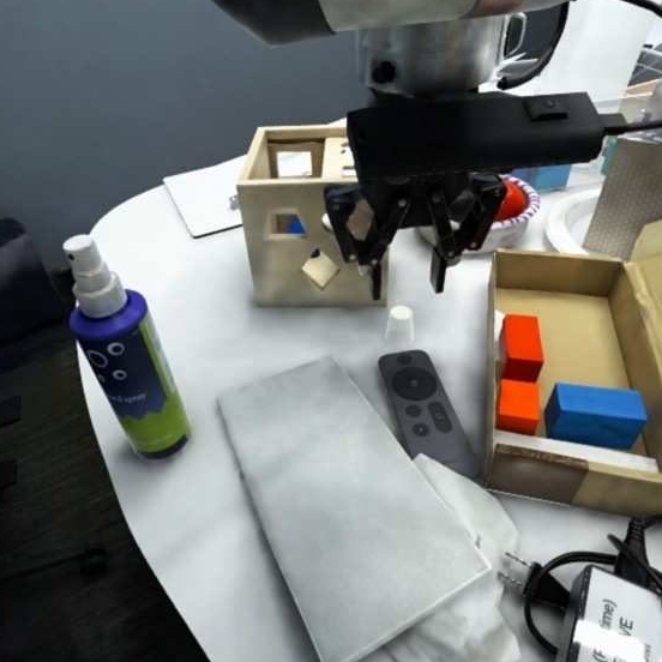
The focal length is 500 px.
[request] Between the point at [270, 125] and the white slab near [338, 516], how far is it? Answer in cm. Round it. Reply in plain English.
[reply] Straight-line distance, the white slab near [338, 516] to the point at [270, 125]: 207cm.
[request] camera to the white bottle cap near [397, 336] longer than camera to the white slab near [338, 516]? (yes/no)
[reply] Yes
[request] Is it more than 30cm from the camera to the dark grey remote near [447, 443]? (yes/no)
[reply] Yes
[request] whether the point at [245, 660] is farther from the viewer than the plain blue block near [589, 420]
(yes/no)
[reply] No
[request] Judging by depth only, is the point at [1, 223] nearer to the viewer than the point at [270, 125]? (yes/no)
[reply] Yes
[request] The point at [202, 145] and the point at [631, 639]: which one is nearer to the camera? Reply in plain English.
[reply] Between the point at [202, 145] and the point at [631, 639], the one that comes first in depth is the point at [631, 639].
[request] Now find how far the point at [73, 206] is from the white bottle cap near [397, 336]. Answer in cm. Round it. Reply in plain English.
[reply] From the white bottle cap near [397, 336] to the point at [73, 206] it is 171cm.
